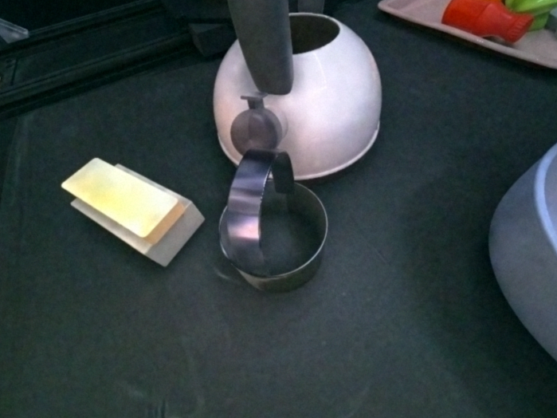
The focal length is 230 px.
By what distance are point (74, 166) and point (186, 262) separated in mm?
147

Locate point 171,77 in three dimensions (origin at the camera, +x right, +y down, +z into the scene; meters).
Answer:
(-0.121, -0.148, 0.260)

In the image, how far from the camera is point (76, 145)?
0.211 m

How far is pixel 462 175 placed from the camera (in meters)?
0.150

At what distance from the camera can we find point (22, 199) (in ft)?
0.591

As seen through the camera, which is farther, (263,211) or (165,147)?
(165,147)

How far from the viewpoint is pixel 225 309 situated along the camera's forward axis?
0.398 feet

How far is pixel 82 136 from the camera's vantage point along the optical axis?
0.217 meters

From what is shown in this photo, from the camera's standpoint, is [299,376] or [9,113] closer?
[299,376]

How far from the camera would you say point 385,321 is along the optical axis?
110 millimetres

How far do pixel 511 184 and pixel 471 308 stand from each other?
0.298 ft

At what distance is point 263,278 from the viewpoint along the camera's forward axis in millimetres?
97

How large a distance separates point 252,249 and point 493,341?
11.9cm

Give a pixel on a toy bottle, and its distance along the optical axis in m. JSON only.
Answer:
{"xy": [484, 17], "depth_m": 0.216}

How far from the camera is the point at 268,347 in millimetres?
110

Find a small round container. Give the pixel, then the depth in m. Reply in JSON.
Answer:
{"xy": [242, 194], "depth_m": 0.072}

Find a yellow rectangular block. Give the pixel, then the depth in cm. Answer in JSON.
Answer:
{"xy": [151, 207], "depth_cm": 12.1}

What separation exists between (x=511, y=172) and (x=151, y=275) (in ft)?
0.783

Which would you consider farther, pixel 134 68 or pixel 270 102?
pixel 134 68

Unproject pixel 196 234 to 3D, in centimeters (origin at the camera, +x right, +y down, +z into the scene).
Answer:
(-5.3, 1.7, 14.8)
